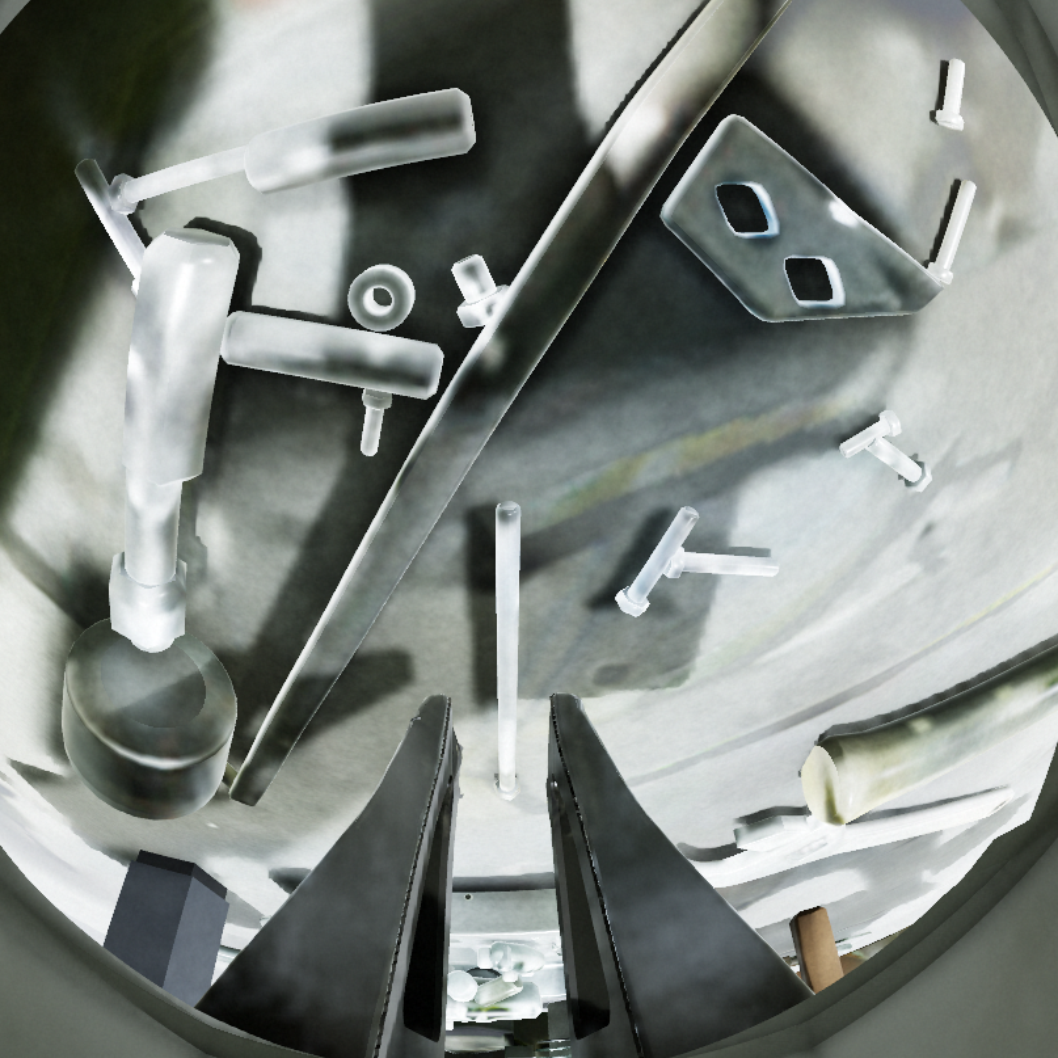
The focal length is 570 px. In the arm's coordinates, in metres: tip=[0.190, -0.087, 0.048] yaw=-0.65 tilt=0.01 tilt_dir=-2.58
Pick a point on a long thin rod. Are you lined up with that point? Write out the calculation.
Long thin rod: pixel (509, 662)
Where the gripper would land: (500, 635)
Offset right in the picture ≈ 0.002 m
Offset up in the picture ≈ -0.007 m
Picture right, in the arm's axes = (cos(yaw), sin(yaw)) = (cos(-0.65), sin(-0.65)) = (0.796, -0.605)
Picture up, in the arm's axes = (-sin(yaw), cos(yaw)) = (0.605, 0.796)
Move = offset right * picture right + offset up * picture up = 0.002 * (0.796, -0.605) + (-0.007) * (0.605, 0.796) = (-0.003, -0.007) m
Goal = tip + move = (0.190, -0.087) + (-0.003, -0.007) = (0.187, -0.094) m
Length of the move = sqrt((-0.003)^2 + (-0.007)^2) = 0.008 m
Lined up (within 0.02 m)? 0.008 < 0.02, so yes
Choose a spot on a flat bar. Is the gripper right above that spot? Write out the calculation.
Flat bar: pixel (470, 422)
Where the gripper would land: (500, 635)
Offset right in the picture ≈ -0.005 m
Offset up in the picture ≈ 0.053 m
Picture right, in the arm's axes = (cos(yaw), sin(yaw)) = (cos(-0.65), sin(-0.65)) = (0.796, -0.605)
Picture up, in the arm's axes = (-sin(yaw), cos(yaw)) = (0.605, 0.796)
Move = offset right * picture right + offset up * picture up = -0.005 * (0.796, -0.605) + 0.053 * (0.605, 0.796) = (0.028, 0.045) m
Goal = tip + move = (0.190, -0.087) + (0.028, 0.045) = (0.218, -0.042) m
Length of the move = sqrt(0.028^2 + 0.045^2) = 0.053 m
Lined up (within 0.02 m)? 0.053 >= 0.02, so no
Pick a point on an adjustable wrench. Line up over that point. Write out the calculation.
Adjustable wrench: pixel (797, 835)
Where the gripper would land: (500, 635)
Offset right in the picture ≈ 0.117 m
Offset up in the picture ≈ -0.124 m
Picture right, in the arm's axes = (cos(yaw), sin(yaw)) = (cos(-0.65), sin(-0.65)) = (0.796, -0.605)
Picture up, in the arm's axes = (-sin(yaw), cos(yaw)) = (0.605, 0.796)
Move = offset right * picture right + offset up * picture up = 0.117 * (0.796, -0.605) + (-0.124) * (0.605, 0.796) = (0.018, -0.169) m
Goal = tip + move = (0.190, -0.087) + (0.018, -0.169) = (0.208, -0.256) m
Length of the move = sqrt(0.018^2 + (-0.169)^2) = 0.170 m
Lined up before moving (within 0.02 m)? 0.170 >= 0.02, so no
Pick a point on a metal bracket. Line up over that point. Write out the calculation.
Metal bracket: pixel (687, 213)
Where the gripper would land: (500, 635)
Offset right in the picture ≈ 0.028 m
Offset up in the picture ≈ 0.084 m
Picture right, in the arm's axes = (cos(yaw), sin(yaw)) = (cos(-0.65), sin(-0.65)) = (0.796, -0.605)
Picture up, in the arm's axes = (-sin(yaw), cos(yaw)) = (0.605, 0.796)
Move = offset right * picture right + offset up * picture up = 0.028 * (0.796, -0.605) + 0.084 * (0.605, 0.796) = (0.073, 0.050) m
Goal = tip + move = (0.190, -0.087) + (0.073, 0.050) = (0.263, -0.037) m
Length of the move = sqrt(0.073^2 + 0.050^2) = 0.088 m
Lined up before moving (within 0.02 m)? 0.088 >= 0.02, so no
